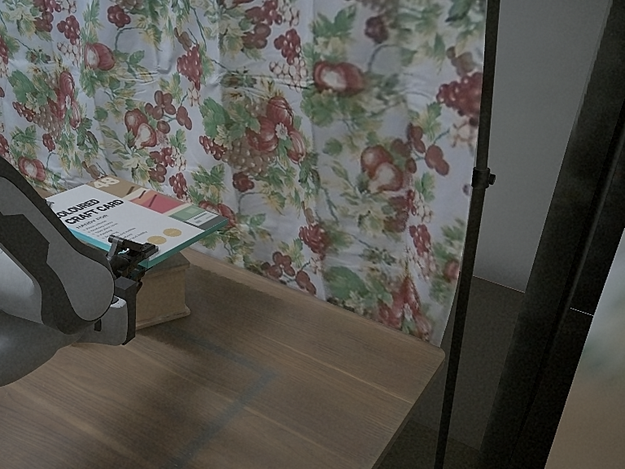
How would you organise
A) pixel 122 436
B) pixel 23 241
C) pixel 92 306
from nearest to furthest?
pixel 23 241 → pixel 92 306 → pixel 122 436

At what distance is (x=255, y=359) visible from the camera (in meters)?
1.131

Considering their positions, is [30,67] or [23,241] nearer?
[23,241]

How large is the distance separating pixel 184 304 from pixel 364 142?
0.446 meters

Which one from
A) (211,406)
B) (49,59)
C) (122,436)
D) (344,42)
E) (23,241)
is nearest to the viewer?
(23,241)

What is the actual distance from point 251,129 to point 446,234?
439mm

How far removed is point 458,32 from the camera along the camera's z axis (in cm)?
99.7

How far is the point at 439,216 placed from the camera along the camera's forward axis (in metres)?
1.100

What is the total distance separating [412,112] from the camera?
1.100 meters

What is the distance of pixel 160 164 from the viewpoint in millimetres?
1447

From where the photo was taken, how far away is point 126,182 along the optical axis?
49.81 inches

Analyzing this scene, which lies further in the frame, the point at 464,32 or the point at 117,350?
the point at 117,350

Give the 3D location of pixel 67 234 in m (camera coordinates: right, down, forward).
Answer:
(-0.263, 0.000, 0.703)

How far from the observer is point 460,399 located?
2426mm

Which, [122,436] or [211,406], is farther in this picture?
[211,406]

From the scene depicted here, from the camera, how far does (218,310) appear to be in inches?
49.27

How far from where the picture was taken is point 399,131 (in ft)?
3.687

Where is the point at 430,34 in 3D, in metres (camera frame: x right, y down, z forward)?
(0.185, -0.314, 1.029)

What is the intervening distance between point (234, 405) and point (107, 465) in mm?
210

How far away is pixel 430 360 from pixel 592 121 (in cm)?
82.2

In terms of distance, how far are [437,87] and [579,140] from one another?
0.761 meters

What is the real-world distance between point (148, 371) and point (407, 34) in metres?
0.690

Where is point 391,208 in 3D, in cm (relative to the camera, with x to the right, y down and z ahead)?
(14.2, -4.6, 118.6)
